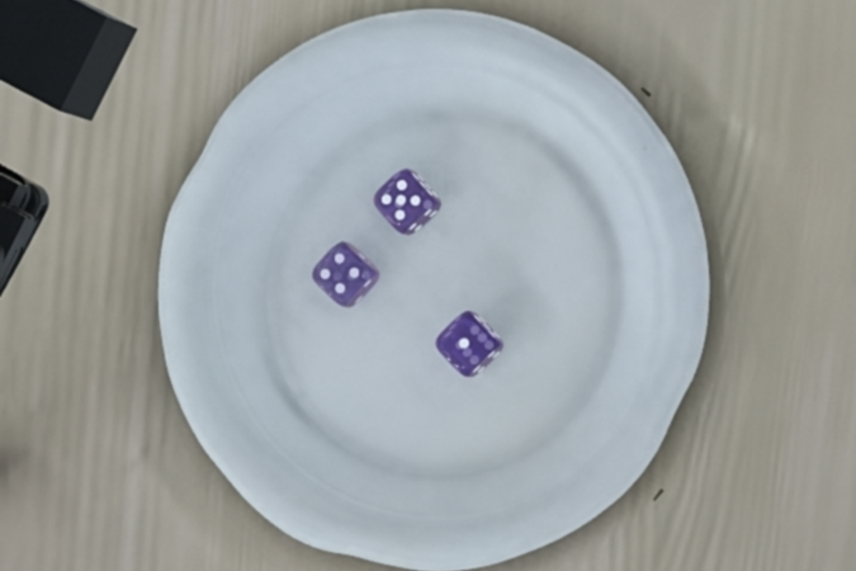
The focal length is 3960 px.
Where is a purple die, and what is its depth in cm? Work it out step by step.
Pixel: (414, 211)
Opposite edges: (386, 181), (427, 222)
Size in pixels = sqrt((427 - 386)^2 + (222 - 181)^2) = 58 px
Real size: about 1.7 cm
Distance = focal length * real size / size in pixels = 3960 * 1.7 / 58 = 116.1 cm
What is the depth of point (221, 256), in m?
1.127
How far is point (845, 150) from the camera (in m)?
1.102
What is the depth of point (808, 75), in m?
1.106
